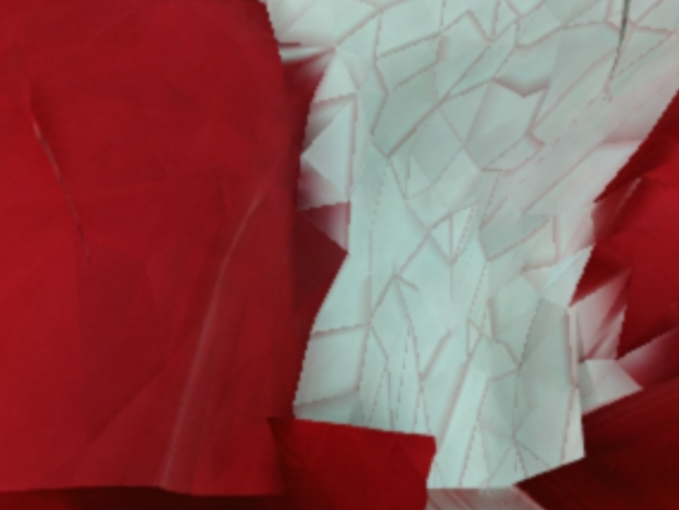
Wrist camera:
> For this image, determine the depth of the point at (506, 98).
8.6 centimetres
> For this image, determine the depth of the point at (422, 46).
7.5 centimetres
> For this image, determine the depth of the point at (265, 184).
6.4 centimetres
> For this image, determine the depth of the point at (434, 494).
10.3 centimetres
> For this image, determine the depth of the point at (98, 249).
5.5 centimetres
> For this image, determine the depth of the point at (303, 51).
6.8 centimetres
